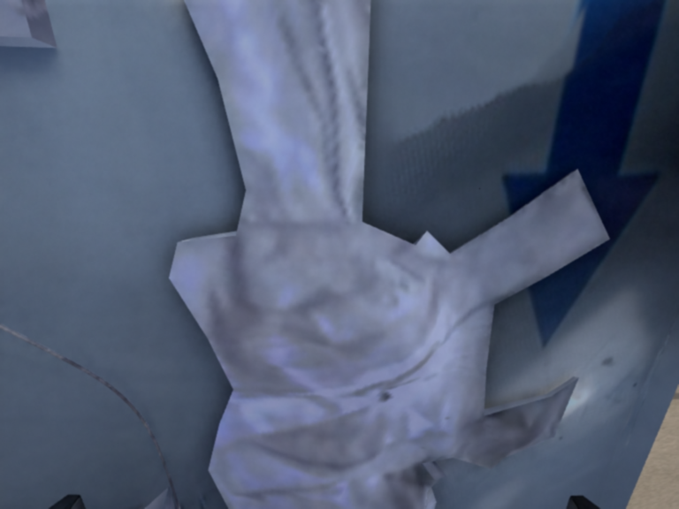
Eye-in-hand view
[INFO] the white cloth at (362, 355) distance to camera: 0.098 meters
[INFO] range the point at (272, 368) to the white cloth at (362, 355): 0.029 meters
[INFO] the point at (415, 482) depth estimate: 0.136 meters
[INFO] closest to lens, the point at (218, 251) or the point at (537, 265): the point at (218, 251)
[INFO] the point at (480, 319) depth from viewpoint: 0.130 meters
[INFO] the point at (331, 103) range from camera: 0.090 meters
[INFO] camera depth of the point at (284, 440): 0.117 meters
